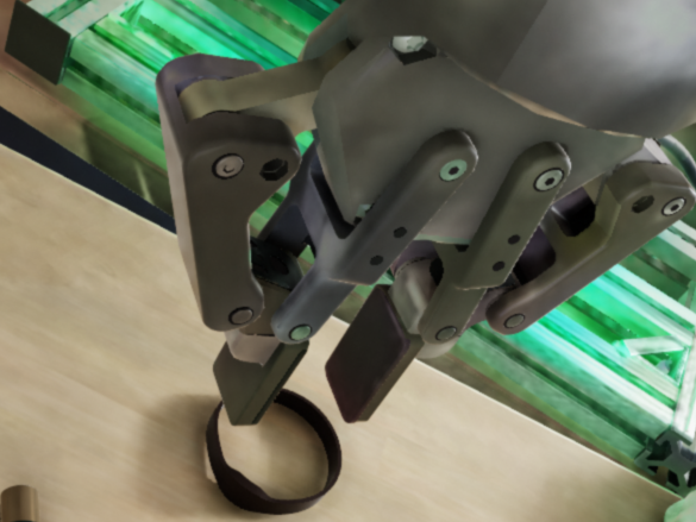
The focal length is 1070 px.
Q: Straight-line distance, the black ring at column 256, row 502 to point column 345, row 153? Give it in m. Use a full sentence.
A: The black ring at column 256, row 502 and point column 345, row 153 sit about 0.244 m from each other.
Q: Straight-line distance, point column 458, row 228 to point column 646, row 306? Give it in m. Use a full sentence.
A: Point column 458, row 228 and point column 646, row 306 sit about 0.491 m from each other.
Q: Straight-line distance, point column 367, row 211 to point column 590, row 412? Give it in m. Use a full sentence.
A: Point column 367, row 211 and point column 590, row 412 sit about 0.454 m from each other.
Q: Straight-line distance, point column 344, row 266 to point column 433, row 497? Give it in m. Use a full sentence.
A: Point column 344, row 266 and point column 433, row 497 sit about 0.272 m from each other.
Q: Checking: how far is point column 345, row 153 from my camera right now? Give it in m. Use a full sentence.
A: The camera is separated from point column 345, row 153 by 0.215 m.
